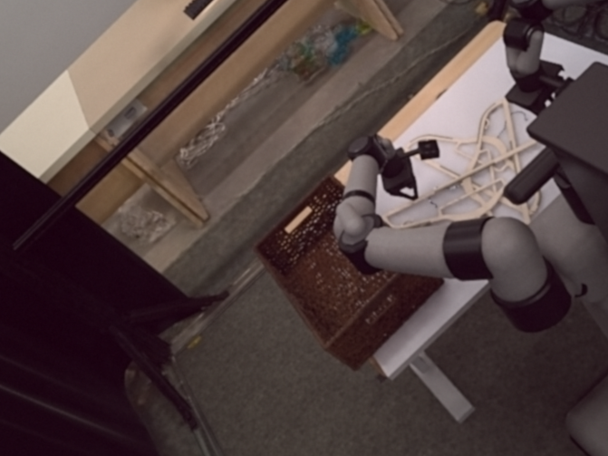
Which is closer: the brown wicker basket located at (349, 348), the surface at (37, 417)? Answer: The brown wicker basket located at (349, 348).
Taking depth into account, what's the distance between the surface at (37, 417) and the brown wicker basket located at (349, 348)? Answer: 1.23m.
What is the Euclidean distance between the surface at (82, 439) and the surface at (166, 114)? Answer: 1.09m.
